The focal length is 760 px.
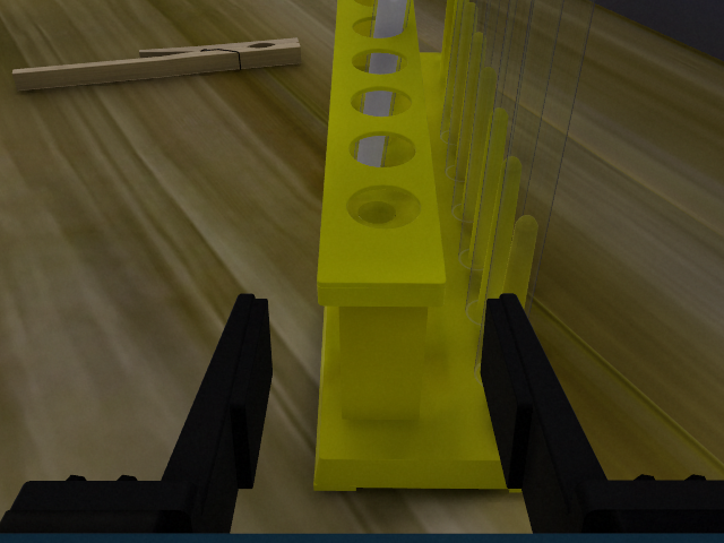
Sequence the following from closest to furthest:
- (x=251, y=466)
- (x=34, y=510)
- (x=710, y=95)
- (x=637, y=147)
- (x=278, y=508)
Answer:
(x=34, y=510) < (x=251, y=466) < (x=278, y=508) < (x=637, y=147) < (x=710, y=95)

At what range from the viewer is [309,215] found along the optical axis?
0.368 meters

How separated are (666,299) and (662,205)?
0.229ft

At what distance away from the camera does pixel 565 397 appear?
146 millimetres

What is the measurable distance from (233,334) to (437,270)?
2.43 inches

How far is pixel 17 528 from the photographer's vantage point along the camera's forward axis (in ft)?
0.355

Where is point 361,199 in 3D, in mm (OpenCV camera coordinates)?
(0, -33, 351)

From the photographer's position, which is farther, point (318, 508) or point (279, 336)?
point (279, 336)

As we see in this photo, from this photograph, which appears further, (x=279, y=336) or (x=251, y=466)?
(x=279, y=336)

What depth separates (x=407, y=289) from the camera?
0.653 feet

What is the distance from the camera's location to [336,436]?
0.251 m

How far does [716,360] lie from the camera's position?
11.71 inches

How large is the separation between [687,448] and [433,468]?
0.093 meters

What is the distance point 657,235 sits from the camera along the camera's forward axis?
0.356 m

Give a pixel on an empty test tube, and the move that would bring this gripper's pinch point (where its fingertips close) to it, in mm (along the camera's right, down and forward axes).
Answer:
[557, 93], offset (45, -61, 4)

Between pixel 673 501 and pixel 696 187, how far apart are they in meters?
0.310

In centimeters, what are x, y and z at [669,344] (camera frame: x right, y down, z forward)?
(12.3, 2.9, 30.4)

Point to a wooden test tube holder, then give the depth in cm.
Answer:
(283, 55), 48.3 cm

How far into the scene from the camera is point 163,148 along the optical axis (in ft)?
1.353
